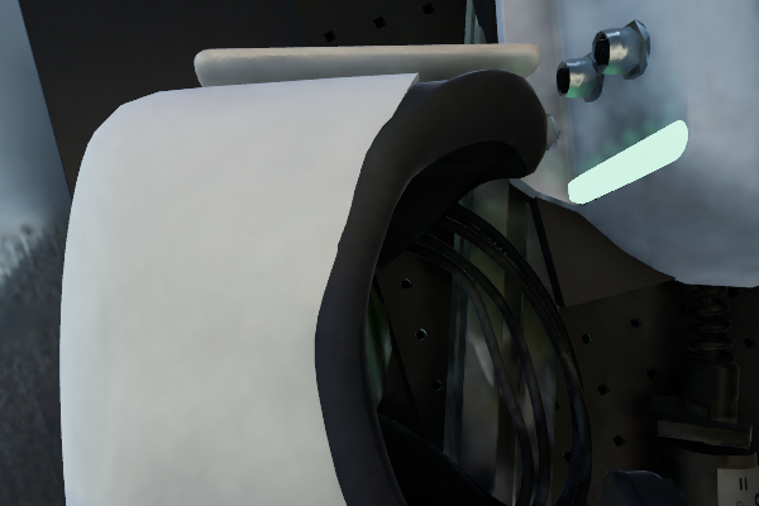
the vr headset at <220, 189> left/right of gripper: left
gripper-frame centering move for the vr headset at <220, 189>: left: 2.2 cm, up: 1.5 cm
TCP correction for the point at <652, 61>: right: 9.9 cm, up: 3.8 cm
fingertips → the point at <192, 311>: 5.4 cm
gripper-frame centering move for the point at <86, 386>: left: 5.1 cm, down: 2.3 cm
